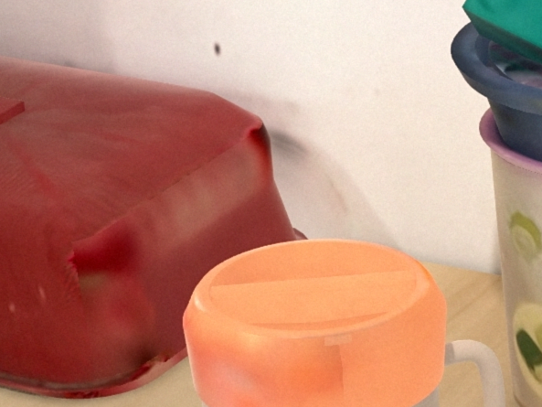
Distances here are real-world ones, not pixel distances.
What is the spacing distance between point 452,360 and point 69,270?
0.46 metres

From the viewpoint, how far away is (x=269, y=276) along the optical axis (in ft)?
6.23

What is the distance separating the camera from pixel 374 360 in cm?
178.3

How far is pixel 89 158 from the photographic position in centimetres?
235.1

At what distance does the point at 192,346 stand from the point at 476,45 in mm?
424

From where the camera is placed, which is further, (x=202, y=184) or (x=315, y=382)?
(x=202, y=184)

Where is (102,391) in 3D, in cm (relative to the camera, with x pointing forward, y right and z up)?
(228.3, -12.7, -14.3)

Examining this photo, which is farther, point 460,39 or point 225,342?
point 460,39

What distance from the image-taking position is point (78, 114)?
242.7cm

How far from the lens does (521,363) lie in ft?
7.19

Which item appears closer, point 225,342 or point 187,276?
point 225,342

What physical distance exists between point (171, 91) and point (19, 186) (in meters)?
0.22

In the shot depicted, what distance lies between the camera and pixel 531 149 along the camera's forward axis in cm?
209.7

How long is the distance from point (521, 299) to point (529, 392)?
0.249 feet

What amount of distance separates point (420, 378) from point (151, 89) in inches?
28.53

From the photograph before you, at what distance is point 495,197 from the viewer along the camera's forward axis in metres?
2.17

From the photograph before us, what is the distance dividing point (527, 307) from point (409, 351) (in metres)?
0.38

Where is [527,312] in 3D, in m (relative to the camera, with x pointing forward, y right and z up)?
(2.161, 0.184, -0.078)

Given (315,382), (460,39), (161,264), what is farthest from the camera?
(161,264)

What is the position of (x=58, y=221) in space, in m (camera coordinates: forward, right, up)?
(2.276, -0.160, -0.014)

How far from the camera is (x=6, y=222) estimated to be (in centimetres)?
228.8

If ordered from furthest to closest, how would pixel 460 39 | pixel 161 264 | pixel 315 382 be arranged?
pixel 161 264
pixel 460 39
pixel 315 382

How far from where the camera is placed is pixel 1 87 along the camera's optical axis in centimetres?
249.7
